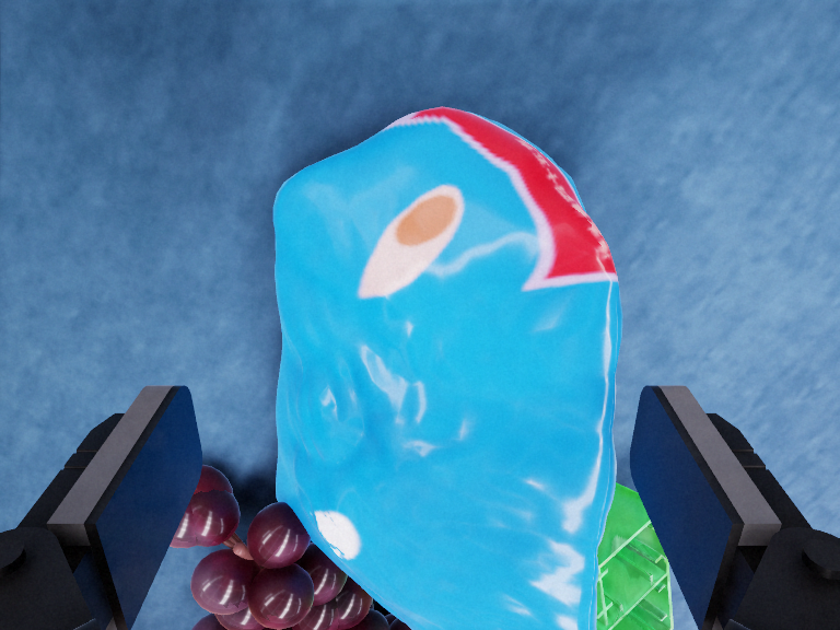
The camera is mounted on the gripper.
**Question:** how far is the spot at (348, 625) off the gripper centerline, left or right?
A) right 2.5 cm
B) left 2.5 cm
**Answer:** B

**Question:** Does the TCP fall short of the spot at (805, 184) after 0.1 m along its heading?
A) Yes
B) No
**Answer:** B

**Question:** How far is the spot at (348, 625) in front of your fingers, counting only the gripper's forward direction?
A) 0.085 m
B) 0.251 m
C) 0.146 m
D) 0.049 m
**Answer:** D

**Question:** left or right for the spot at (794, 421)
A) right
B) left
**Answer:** A

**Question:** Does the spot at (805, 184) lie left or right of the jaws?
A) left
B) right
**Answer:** B

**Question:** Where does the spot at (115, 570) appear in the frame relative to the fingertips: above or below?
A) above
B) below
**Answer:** B

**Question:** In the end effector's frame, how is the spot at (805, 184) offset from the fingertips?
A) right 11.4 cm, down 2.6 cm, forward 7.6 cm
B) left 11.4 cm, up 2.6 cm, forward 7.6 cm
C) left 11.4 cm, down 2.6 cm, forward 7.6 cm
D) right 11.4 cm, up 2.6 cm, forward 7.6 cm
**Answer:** D

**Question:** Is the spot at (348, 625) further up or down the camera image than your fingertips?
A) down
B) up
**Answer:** A

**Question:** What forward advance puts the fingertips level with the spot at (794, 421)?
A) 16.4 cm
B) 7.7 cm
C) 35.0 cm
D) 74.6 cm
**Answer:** B

